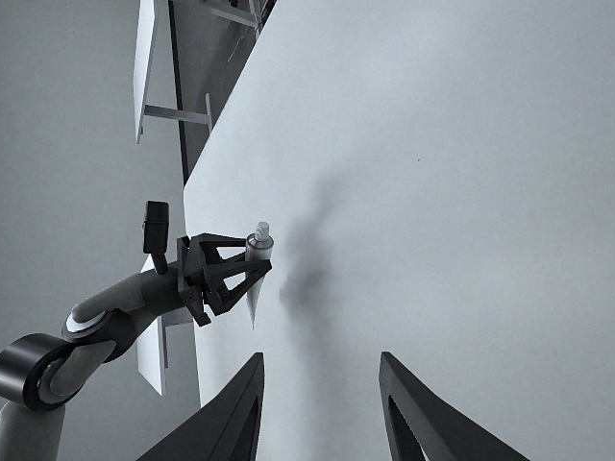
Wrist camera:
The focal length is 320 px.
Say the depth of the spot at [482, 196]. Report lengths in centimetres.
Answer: approximately 23 cm
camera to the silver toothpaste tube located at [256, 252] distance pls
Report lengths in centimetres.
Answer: approximately 39 cm
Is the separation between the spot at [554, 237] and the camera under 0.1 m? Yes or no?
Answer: no
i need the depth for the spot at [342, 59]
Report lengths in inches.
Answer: approximately 14 in
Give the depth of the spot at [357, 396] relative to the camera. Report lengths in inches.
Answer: approximately 14 in
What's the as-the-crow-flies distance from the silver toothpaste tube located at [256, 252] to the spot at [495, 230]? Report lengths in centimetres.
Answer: approximately 25 cm
